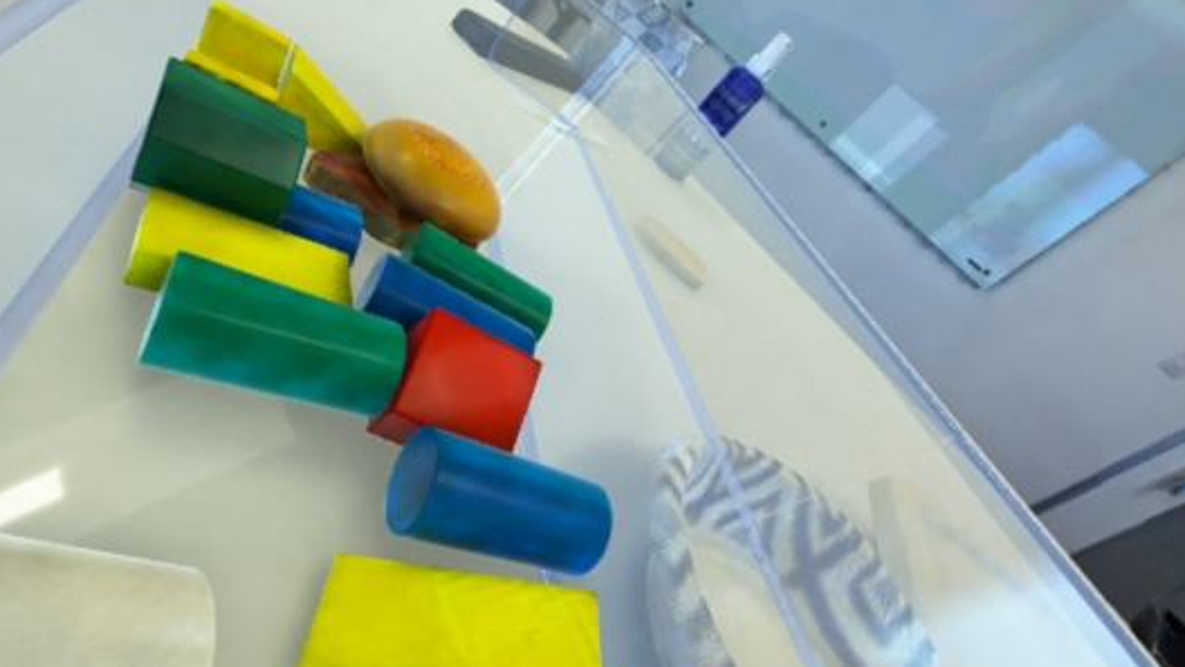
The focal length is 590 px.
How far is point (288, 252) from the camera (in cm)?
18.4
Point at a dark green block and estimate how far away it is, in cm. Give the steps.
Pixel: (205, 115)
Edges: (204, 203), (242, 89)
Apparent span = sqrt((242 - 204)^2 + (203 - 89)^2) = 120 px
Actual span ≈ 3.7 cm
Distance from the camera = focal length * actual span / apparent span = 590 * 3.7 / 120 = 18.2 cm
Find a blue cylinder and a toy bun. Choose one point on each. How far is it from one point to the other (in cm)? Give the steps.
Blue cylinder: pixel (481, 479), depth ≈ 14.9 cm
Toy bun: pixel (423, 189), depth ≈ 24.2 cm
Offset across the image ≈ 10.2 cm
Depth offset = 24.2 - 14.9 = 9.3 cm
Straight-line distance = sqrt(offset across the image^2 + depth offset^2) = sqrt(10.2^2 + 9.3^2) = 13.8 cm
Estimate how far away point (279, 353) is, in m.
0.144
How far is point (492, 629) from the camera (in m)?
0.134
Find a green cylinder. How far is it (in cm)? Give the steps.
Pixel: (337, 369)
Edges: (155, 305), (396, 386)
Apparent span = sqrt((396 - 155)^2 + (386 - 305)^2) = 254 px
Actual span ≈ 5.9 cm
Distance from the camera = focal length * actual span / apparent span = 590 * 5.9 / 254 = 13.7 cm
